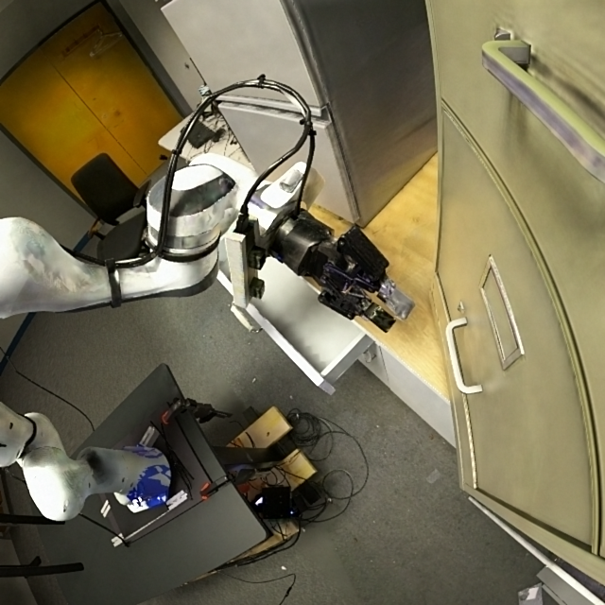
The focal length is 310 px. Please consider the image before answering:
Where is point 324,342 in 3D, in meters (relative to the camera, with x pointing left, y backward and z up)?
(-0.057, -0.779, -0.102)

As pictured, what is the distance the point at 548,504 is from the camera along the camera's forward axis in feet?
0.423

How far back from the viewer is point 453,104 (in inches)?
7.76

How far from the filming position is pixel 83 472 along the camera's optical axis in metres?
0.434

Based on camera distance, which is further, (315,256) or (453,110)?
(315,256)

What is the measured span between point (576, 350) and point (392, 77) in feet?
1.995

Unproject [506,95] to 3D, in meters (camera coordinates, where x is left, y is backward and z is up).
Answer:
(-0.112, -0.116, 0.113)

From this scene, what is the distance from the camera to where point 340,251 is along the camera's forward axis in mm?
324

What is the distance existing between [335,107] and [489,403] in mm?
493

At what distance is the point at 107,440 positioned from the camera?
0.826 metres

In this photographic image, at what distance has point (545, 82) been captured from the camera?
0.258 ft

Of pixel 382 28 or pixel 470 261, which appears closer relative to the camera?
pixel 470 261

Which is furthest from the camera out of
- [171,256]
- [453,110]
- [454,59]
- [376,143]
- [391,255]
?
[391,255]

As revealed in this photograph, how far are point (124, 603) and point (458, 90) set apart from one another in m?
1.387

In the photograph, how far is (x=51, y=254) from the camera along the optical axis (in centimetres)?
26.0

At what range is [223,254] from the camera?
3.281 feet

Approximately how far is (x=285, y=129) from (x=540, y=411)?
61.1 centimetres

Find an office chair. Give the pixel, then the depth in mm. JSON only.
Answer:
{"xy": [130, 247], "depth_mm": 1797}
